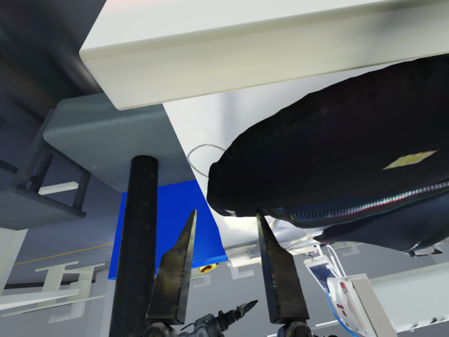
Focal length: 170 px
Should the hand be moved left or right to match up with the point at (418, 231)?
right

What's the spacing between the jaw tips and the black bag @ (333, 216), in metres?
0.123 meters

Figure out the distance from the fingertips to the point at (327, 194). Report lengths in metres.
0.088 meters

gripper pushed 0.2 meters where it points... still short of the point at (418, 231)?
no

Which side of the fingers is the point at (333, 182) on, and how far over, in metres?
0.076 meters to the right

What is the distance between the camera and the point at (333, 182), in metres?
0.122 meters

